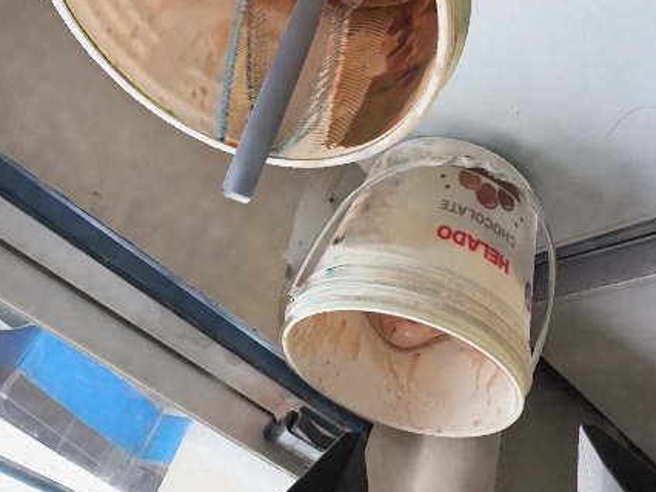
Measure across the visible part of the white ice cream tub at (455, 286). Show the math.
True span ≈ 25.9 cm
Opposite edges: (380, 424), (468, 142)
Span in the image = sqrt((468 - 380)^2 + (424 - 142)^2) = 295 px
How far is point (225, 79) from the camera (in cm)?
39.0
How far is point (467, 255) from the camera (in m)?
0.50
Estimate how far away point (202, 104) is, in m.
0.37
